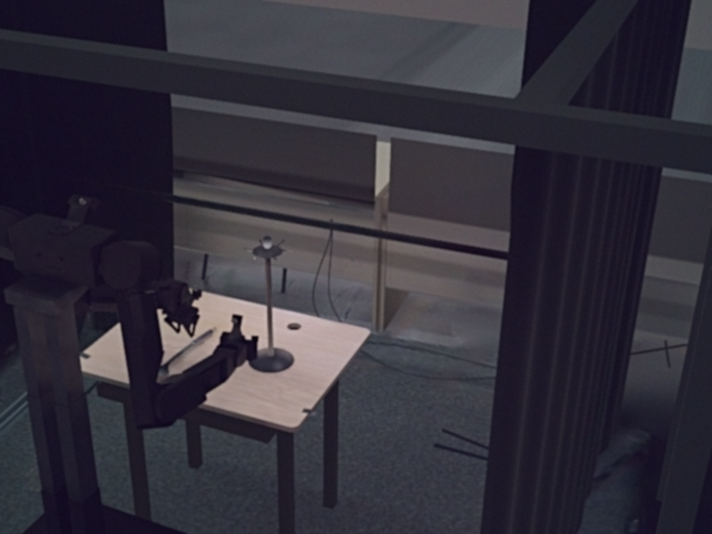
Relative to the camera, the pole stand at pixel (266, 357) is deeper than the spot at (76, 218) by 0.56 m.
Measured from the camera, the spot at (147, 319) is 2.46 m away.
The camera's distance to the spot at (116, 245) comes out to 2.46 m.
